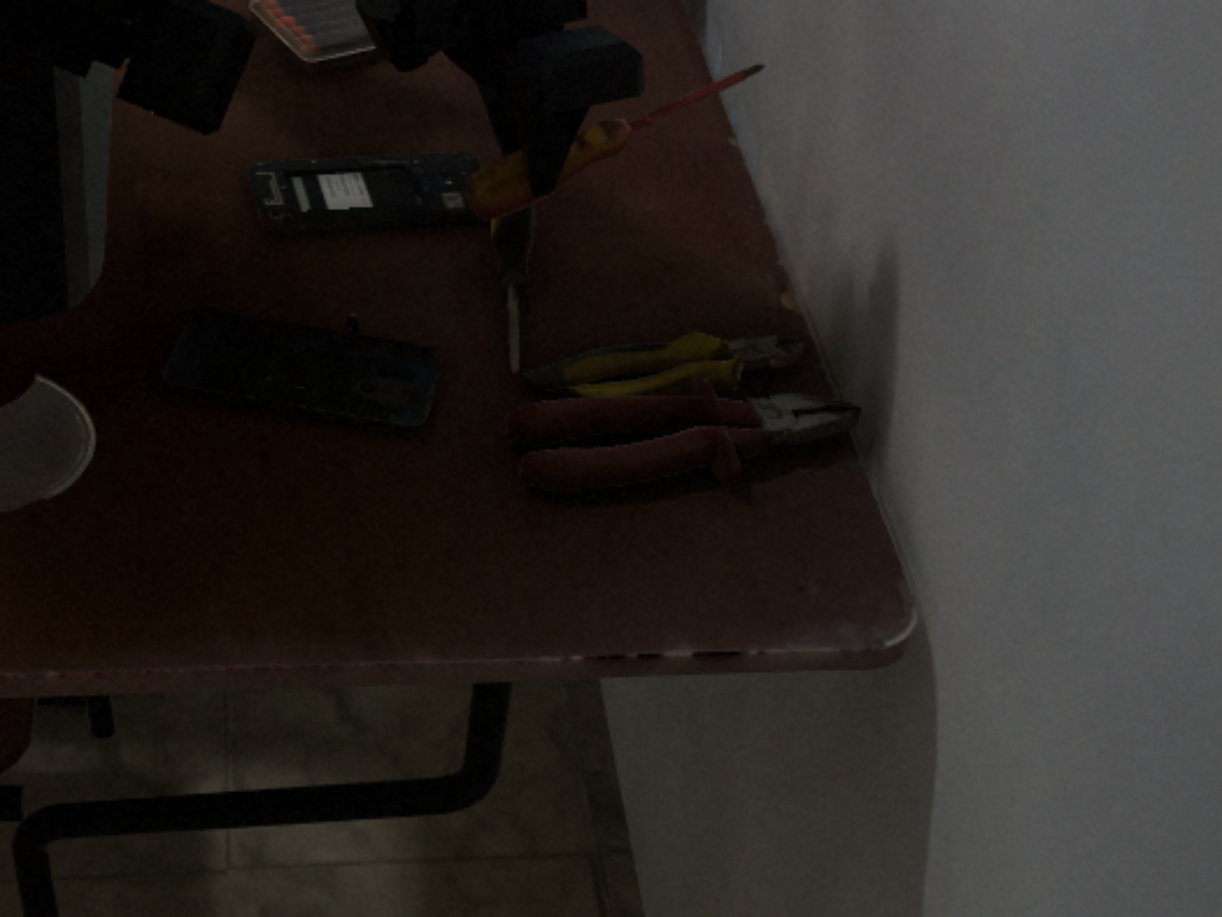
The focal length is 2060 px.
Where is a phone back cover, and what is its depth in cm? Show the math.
Position in the image: (199, 364)
Edge pixels: (172, 347), (432, 391)
Size in pixels = sqrt((432 - 172)**2 + (391 - 347)**2) = 264 px
Physical size ~ 14.1 cm
Depth = focal length * physical size / size in pixels = 2060 * 14.1 / 264 = 110.0 cm
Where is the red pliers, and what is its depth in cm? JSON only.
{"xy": [729, 427], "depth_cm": 108.6}
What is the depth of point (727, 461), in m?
1.061
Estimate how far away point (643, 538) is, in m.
1.038
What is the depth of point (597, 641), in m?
0.981
